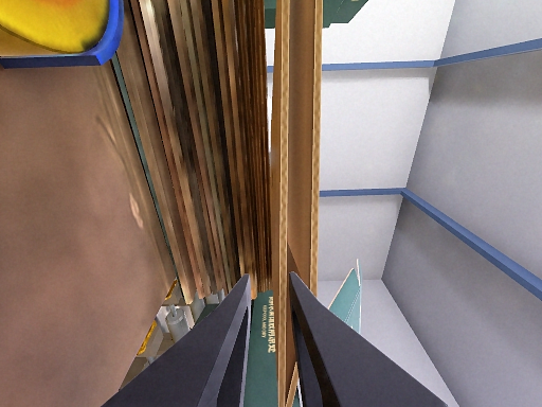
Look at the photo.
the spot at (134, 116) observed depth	9 inches
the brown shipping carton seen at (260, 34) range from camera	8 inches
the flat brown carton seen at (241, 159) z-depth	9 inches
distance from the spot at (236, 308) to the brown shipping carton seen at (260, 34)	9 inches
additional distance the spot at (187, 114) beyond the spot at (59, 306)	3 inches
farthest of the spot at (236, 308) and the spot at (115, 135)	The spot at (115, 135)
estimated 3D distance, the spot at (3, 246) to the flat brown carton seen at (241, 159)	7 inches
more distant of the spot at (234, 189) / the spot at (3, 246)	The spot at (234, 189)
